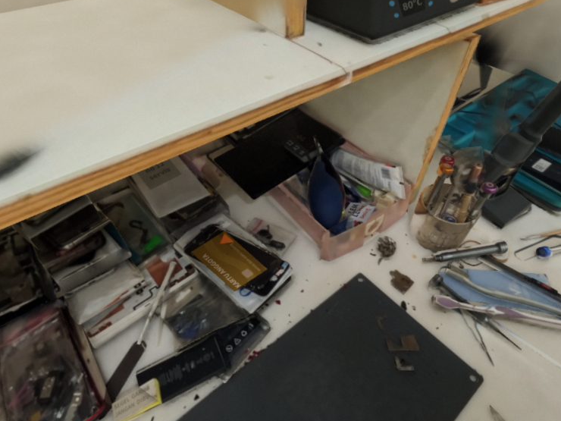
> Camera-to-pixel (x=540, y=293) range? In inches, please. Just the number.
18.9
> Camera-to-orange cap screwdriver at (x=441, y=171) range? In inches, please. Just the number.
18.3
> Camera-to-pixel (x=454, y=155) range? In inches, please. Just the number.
19.4
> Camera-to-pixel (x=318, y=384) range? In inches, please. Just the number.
15.8
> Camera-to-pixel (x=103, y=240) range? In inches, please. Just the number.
17.5
